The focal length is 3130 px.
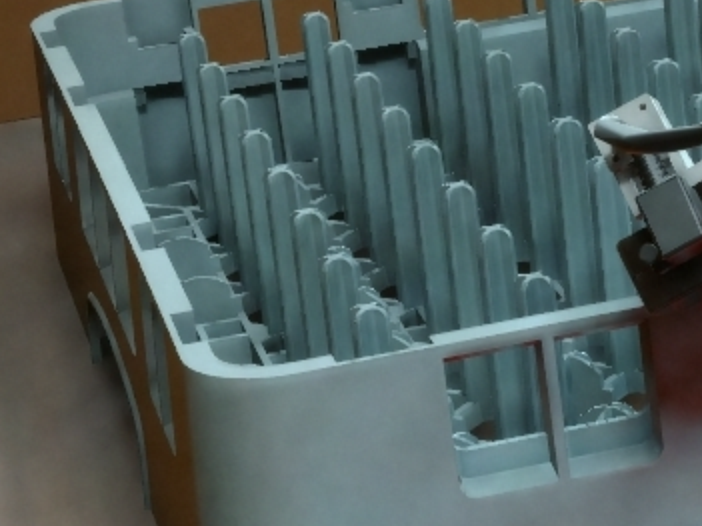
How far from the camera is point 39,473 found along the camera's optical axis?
1123 millimetres

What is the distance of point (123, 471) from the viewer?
1.11 meters

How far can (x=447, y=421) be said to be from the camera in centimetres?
90.4

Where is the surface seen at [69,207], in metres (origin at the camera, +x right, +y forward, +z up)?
(-0.112, 1.256, 0.022)

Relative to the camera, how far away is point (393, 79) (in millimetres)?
1390

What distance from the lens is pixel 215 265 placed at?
1248 mm

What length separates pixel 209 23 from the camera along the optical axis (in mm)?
1573

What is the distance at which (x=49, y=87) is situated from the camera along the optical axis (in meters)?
1.29

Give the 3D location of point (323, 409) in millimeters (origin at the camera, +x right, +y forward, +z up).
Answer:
(-8, 896, -42)

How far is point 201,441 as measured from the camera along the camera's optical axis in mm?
912

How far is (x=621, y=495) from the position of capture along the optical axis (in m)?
0.92
